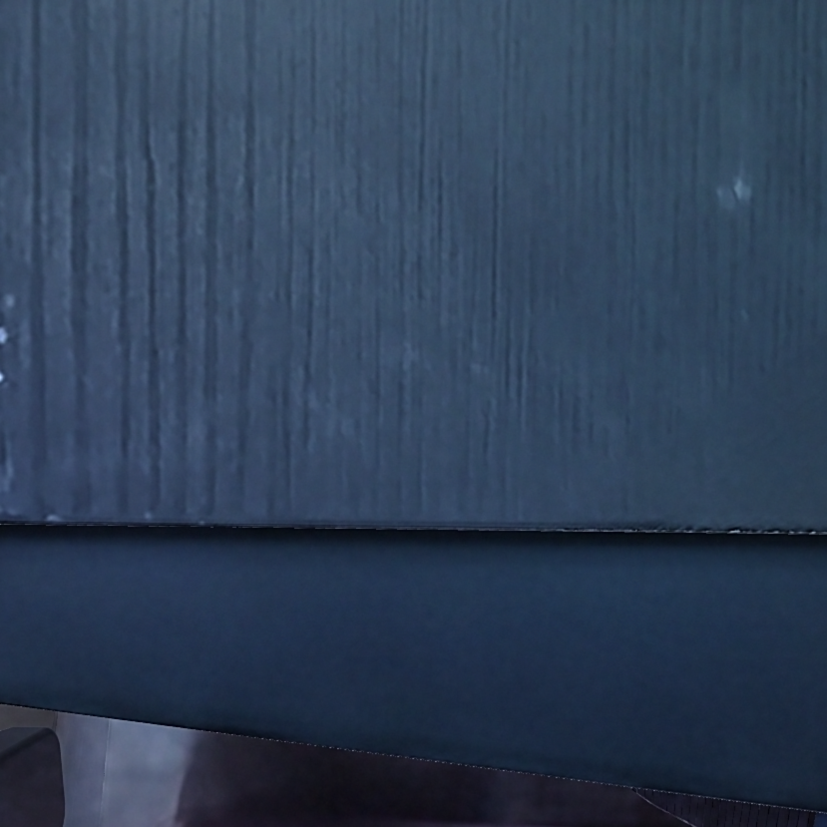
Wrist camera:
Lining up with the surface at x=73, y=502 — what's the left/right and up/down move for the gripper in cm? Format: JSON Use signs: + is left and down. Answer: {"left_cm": 6.3, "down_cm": -1.6}
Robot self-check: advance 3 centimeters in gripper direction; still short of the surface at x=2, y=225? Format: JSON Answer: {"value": true}
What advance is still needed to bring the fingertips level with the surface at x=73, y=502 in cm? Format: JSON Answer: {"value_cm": 5.9}
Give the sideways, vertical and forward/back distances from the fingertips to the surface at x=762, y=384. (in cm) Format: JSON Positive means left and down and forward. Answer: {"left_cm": -4.0, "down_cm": -3.1, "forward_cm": 7.4}
